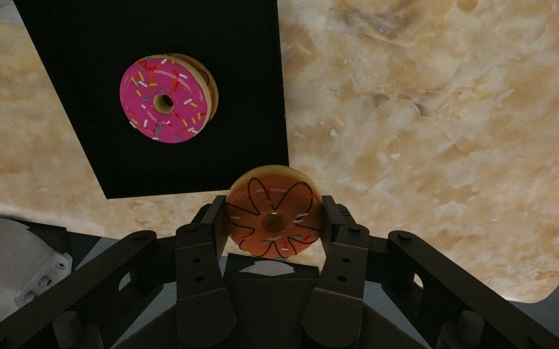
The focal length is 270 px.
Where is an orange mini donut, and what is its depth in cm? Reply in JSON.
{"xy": [241, 224], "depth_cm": 13.8}
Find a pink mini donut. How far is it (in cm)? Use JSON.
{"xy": [172, 78], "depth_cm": 15.8}
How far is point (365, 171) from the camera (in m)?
0.41
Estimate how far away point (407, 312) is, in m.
0.10
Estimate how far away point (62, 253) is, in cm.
46.0
